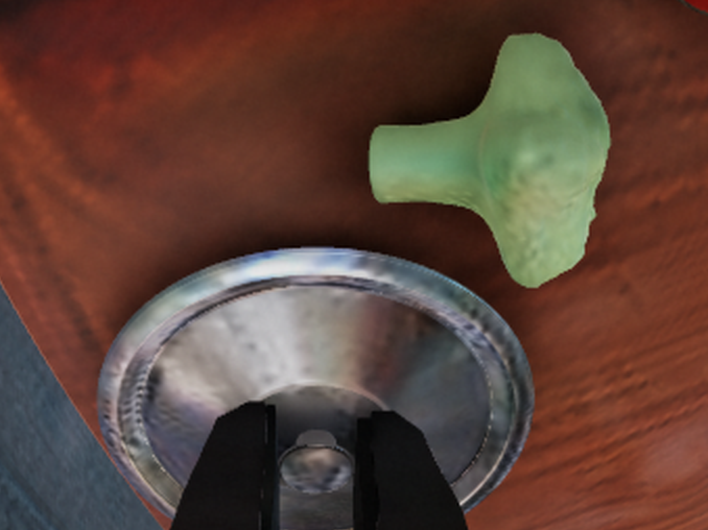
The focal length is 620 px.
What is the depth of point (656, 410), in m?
0.143
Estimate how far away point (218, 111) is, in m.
0.111
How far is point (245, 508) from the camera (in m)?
0.095
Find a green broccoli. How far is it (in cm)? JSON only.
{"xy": [533, 153], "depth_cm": 8.2}
